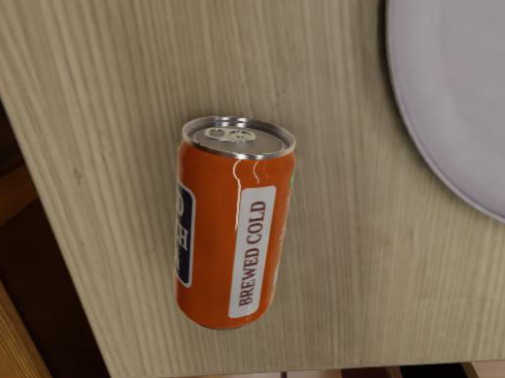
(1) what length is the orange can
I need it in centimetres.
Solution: close to 11 cm
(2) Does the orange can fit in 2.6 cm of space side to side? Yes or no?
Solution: No.
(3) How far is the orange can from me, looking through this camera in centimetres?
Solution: Maybe 16 cm.
